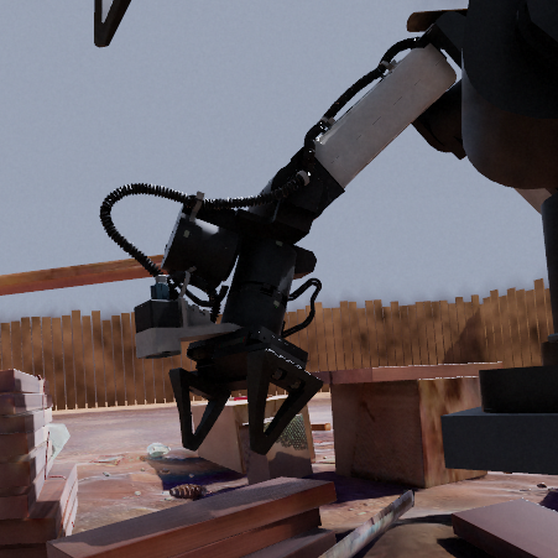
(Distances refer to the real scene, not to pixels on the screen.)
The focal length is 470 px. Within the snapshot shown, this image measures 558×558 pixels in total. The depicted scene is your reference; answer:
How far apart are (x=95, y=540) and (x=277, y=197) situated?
0.33m

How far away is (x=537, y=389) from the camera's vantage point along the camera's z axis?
0.383ft

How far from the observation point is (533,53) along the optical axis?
0.607 feet

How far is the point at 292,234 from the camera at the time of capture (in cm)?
48.1

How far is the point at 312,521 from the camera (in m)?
0.41

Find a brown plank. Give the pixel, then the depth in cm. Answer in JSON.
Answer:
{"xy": [137, 547], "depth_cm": 28.2}

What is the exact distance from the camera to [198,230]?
445mm

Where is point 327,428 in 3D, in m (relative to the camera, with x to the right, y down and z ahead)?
(0.130, 0.459, 1.451)

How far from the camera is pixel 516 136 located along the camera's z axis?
7.98 inches

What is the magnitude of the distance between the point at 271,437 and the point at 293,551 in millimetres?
91

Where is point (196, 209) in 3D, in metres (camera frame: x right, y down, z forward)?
(-0.081, -0.060, 0.447)

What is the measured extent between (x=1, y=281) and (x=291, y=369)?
15.43 inches

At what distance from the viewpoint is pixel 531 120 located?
189 millimetres

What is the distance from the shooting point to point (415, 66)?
1.901 feet

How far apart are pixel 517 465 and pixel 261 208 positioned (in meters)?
0.41
